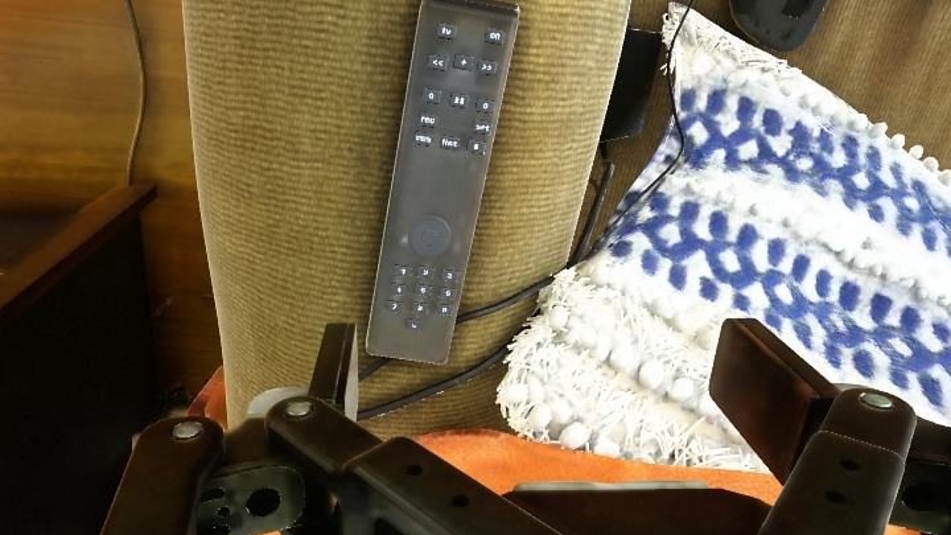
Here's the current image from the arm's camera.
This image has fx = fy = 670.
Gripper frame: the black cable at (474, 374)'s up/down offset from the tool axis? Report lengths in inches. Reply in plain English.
In the gripper frame, the vertical correction needed to align with the black cable at (474, 374) is 4.2 inches down.
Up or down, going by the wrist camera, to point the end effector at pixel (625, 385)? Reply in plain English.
To be aimed dead at pixel (625, 385), I should move in my camera view down.
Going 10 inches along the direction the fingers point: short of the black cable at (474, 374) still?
no
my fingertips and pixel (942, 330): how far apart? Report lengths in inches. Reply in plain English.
From the fingertips, the distance to pixel (942, 330) comes to 17.4 inches.
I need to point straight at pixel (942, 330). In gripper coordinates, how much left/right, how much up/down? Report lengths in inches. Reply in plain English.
Aligning the claw with pixel (942, 330) in the gripper frame takes 13.3 inches to the right and 4.7 inches down.
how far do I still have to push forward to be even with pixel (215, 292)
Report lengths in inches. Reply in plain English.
Along where the gripper points, the separation between its tips and pixel (215, 292) is 10.3 inches.
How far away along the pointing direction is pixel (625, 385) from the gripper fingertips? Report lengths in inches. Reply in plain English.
Along where the gripper points, the separation between its tips and pixel (625, 385) is 6.6 inches.
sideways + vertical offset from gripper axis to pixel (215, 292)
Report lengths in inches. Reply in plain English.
The in-plane displacement from the gripper axis to pixel (215, 292) amounts to 6.1 inches to the left and 3.7 inches down.
